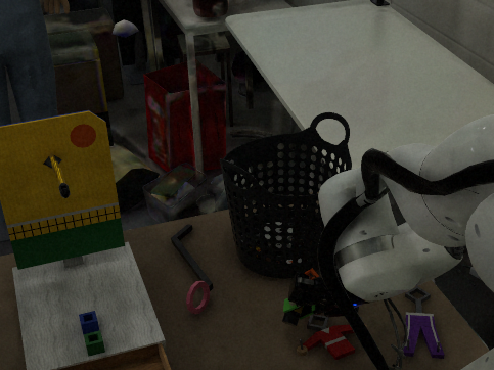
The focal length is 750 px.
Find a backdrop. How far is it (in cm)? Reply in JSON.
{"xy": [16, 151], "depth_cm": 125.4}
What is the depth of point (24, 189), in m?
1.294
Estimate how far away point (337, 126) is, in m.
1.968
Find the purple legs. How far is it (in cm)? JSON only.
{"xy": [414, 323], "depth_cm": 131.6}
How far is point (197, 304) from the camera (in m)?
1.398
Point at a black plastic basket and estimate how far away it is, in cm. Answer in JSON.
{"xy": [254, 152], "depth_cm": 152.2}
